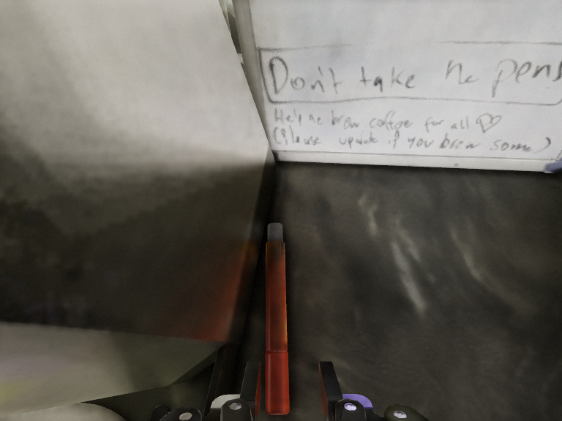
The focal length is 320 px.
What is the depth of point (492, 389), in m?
0.23
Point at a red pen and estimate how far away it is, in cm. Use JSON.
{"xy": [272, 304], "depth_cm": 26.5}
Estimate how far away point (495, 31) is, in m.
0.22
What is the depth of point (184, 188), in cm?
15.8
